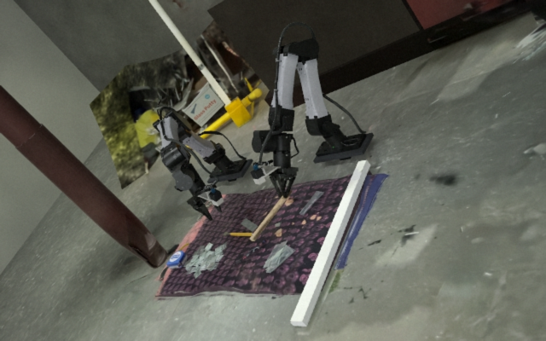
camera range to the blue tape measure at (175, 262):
2.33 m.
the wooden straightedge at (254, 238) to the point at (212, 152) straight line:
0.62 m.
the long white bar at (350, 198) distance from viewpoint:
1.96 m.
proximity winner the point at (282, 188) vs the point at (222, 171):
The point at (282, 188).
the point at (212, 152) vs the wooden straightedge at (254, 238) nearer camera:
The wooden straightedge at (254, 238).
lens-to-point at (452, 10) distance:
2.29 m.
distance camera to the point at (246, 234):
2.20 m.
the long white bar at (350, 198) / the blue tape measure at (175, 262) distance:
0.75 m.
